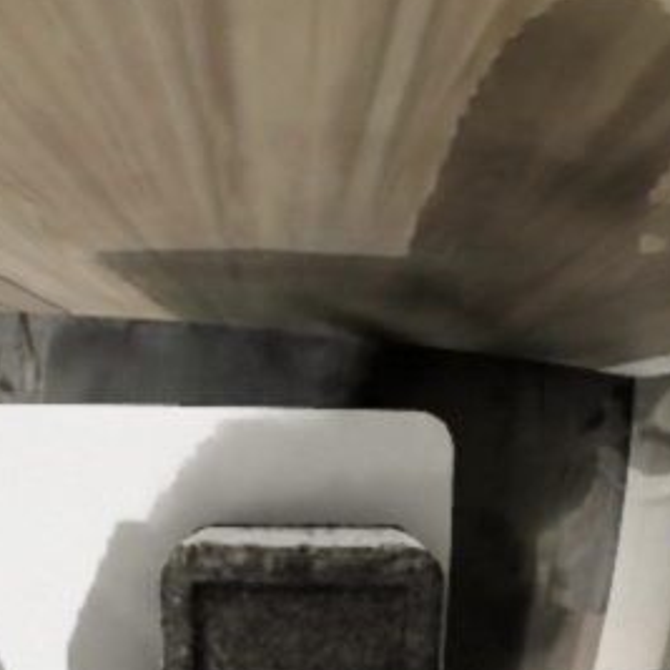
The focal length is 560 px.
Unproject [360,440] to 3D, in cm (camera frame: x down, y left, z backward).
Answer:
(2.3, -0.6, -12.2)

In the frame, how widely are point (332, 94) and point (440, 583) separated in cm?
23.8

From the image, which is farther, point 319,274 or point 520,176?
point 319,274

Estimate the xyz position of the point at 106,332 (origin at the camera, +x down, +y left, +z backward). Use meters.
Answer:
(-0.012, 0.387, -0.910)

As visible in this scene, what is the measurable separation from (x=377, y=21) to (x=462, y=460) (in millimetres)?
806

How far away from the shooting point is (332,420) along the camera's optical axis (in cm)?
12.3

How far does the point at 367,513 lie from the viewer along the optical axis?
119 mm

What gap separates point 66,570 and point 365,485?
0.237ft

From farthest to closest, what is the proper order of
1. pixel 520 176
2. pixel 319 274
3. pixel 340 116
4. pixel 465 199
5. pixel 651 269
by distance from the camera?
1. pixel 319 274
2. pixel 651 269
3. pixel 465 199
4. pixel 520 176
5. pixel 340 116

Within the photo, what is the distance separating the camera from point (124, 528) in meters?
0.115

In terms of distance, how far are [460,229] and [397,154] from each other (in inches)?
4.77

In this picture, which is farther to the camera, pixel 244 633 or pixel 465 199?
pixel 465 199

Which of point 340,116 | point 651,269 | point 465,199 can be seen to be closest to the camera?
point 340,116

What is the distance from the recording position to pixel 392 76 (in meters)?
0.243

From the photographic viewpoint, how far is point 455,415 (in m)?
0.924

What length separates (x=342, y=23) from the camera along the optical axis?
0.209 metres

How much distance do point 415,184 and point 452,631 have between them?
800 mm

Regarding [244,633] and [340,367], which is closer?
[244,633]

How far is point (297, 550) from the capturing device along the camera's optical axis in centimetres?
8.9

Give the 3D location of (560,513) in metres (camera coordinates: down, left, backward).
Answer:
(0.302, -0.404, -0.908)

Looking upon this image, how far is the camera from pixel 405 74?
0.789ft

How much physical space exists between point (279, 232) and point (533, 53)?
0.291 metres

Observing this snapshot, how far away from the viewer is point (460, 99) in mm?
254
